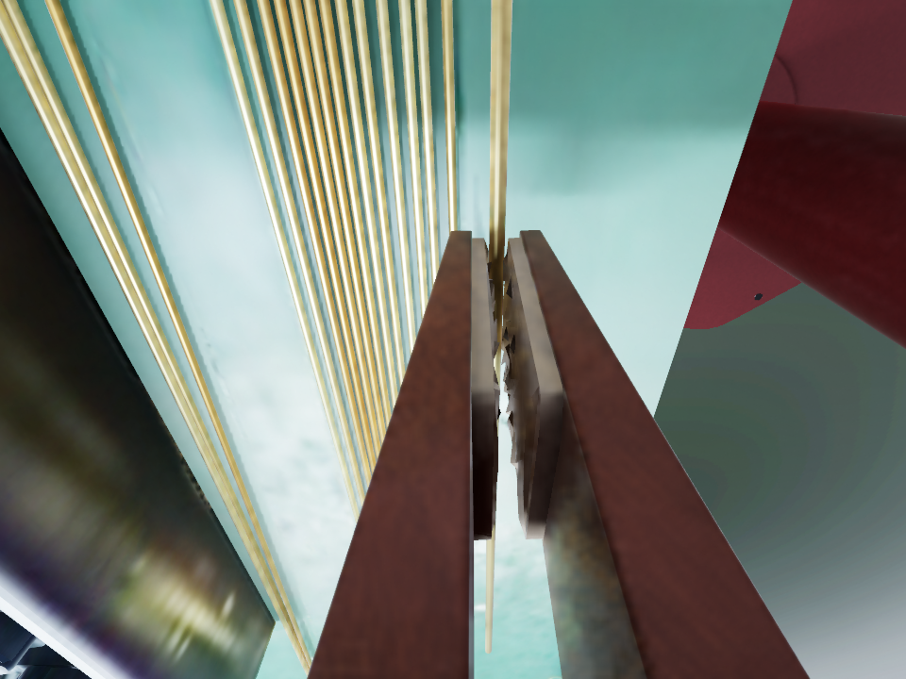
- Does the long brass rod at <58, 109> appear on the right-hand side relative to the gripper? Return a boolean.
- False
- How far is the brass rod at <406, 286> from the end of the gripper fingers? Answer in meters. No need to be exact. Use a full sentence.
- The brass rod at <406, 286> lies roughly 0.06 meters from the fingertips.
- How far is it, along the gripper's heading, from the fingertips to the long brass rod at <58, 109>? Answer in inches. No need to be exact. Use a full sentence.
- The gripper's remaining advance to be level with the long brass rod at <58, 109> is 2 inches.
